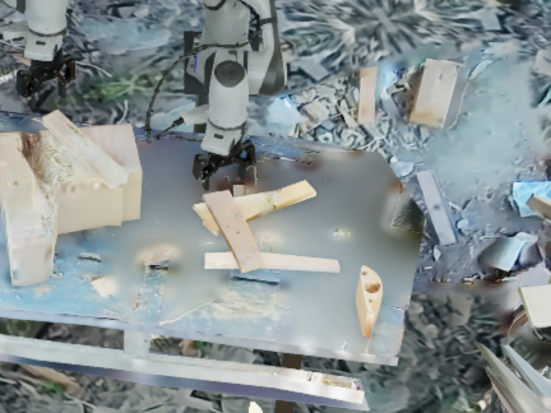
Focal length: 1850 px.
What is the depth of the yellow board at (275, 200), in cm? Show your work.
Physical size ≈ 20.0 cm
Opposite edges: (239, 210), (315, 191)
Size in pixels = √((315 - 239)² + (210 - 191)²) = 78 px
Distance from the camera = focal length · physical size / size in pixels = 1850 · 20.0 / 78 = 474.4 cm
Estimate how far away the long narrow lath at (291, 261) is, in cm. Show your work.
Physical size ≈ 17.7 cm
Opposite edges: (264, 260), (339, 264)
Size in pixels = √((339 - 264)² + (264 - 260)²) = 75 px
Distance from the camera = focal length · physical size / size in pixels = 1850 · 17.7 / 75 = 436.6 cm
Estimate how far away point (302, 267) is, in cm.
435.3
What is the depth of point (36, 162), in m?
4.364
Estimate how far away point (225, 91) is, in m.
4.055
